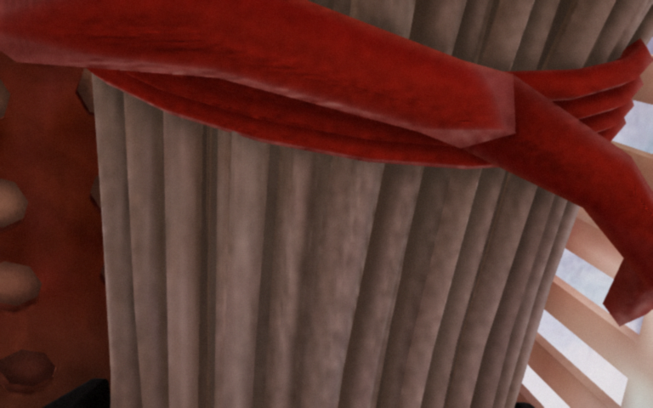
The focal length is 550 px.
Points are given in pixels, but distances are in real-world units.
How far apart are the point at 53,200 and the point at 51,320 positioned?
2.9 centimetres

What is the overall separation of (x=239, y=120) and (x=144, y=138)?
0.057 feet

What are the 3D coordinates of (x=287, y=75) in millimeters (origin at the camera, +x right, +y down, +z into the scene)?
(-2, -8, 34)

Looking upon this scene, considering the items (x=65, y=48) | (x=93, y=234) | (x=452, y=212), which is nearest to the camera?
(x=65, y=48)

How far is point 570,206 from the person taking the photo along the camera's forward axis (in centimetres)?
7.8

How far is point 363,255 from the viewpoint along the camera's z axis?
5.8 cm

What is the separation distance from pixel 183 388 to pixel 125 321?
0.042ft

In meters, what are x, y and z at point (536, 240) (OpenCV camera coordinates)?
(0.026, 0.005, 0.068)

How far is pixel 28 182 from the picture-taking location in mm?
112

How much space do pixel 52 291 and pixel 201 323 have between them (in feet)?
0.22

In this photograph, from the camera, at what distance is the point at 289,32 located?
0.03m

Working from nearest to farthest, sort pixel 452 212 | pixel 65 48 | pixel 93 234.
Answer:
pixel 65 48, pixel 452 212, pixel 93 234

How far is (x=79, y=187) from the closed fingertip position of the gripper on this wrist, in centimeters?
6.7

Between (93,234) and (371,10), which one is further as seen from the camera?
(93,234)

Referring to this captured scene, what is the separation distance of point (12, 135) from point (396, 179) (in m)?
0.09

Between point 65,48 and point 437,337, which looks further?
point 437,337

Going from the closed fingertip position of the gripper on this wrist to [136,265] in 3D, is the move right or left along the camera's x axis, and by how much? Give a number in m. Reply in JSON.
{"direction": "left", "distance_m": 0.021}

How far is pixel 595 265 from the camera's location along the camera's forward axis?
0.11 meters

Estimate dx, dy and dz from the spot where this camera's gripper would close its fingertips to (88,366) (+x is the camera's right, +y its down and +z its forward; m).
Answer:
(-0.052, -0.005, 0.018)

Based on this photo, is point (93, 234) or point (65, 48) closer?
point (65, 48)

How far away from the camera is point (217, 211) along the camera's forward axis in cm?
6.2

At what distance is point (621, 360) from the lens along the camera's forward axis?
0.340ft

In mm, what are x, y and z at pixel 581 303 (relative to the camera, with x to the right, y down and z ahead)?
(52, 20, 113)

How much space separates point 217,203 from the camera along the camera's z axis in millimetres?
62

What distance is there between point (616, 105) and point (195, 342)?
2.17 inches

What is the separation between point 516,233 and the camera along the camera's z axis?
0.207ft
